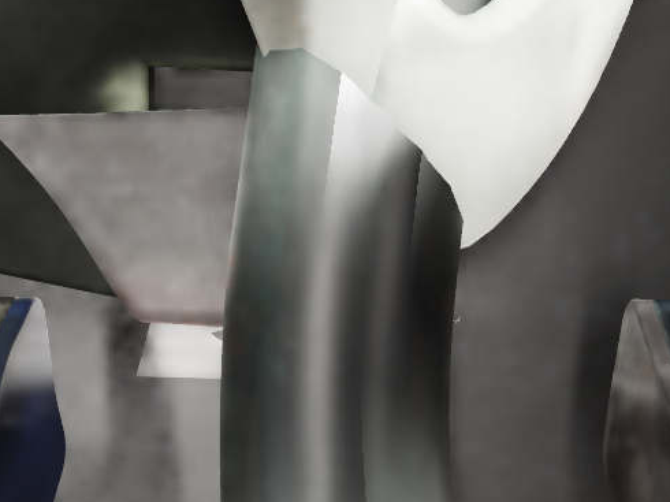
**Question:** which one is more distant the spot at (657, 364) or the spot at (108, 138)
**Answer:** the spot at (108, 138)

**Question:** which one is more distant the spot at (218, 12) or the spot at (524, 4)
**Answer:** the spot at (218, 12)

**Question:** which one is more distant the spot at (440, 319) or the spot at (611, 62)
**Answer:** the spot at (611, 62)

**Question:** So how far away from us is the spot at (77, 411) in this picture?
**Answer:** 171 mm

